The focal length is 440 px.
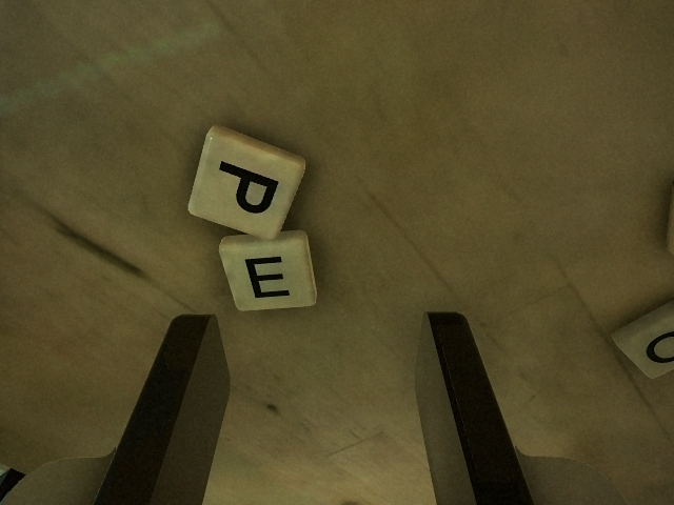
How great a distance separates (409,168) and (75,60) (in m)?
0.064

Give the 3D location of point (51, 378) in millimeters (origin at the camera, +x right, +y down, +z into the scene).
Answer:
(-82, 36, 128)

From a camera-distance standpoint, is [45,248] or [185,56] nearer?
[185,56]

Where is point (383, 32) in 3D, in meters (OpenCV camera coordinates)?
(0.008, -0.037, 0.075)

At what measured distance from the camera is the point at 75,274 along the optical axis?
0.346 ft

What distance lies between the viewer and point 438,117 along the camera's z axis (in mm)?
83

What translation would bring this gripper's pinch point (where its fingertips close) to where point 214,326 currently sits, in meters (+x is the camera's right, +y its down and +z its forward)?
(-0.019, -0.004, -0.007)

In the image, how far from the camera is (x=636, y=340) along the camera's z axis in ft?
0.359

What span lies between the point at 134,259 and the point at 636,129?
0.355 feet

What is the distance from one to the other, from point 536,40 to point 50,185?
97 millimetres

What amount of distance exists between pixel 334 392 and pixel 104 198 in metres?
0.080

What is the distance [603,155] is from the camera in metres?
0.087

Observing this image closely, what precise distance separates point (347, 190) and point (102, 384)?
0.094 meters

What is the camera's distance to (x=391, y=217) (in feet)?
0.314

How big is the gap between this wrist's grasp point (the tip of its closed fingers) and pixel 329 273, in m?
0.022

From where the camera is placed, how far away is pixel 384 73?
0.079 m

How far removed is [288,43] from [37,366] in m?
0.113

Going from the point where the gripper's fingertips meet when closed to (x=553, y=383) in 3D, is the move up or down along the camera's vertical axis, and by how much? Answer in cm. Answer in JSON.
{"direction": "down", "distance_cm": 2.0}

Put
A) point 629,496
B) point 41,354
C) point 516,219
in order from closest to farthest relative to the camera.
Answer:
point 516,219, point 41,354, point 629,496

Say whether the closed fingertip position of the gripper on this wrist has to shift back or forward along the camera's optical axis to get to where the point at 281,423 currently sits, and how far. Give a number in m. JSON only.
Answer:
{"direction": "forward", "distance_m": 0.052}

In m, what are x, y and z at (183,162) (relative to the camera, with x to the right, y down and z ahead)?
(-0.031, -0.018, 0.089)

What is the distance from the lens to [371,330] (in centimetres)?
11.6

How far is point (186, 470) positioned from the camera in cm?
6.5

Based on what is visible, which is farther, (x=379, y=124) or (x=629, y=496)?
(x=629, y=496)

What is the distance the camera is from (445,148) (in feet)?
0.285

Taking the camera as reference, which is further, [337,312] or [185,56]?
[337,312]

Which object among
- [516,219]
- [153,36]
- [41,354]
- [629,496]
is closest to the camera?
[153,36]
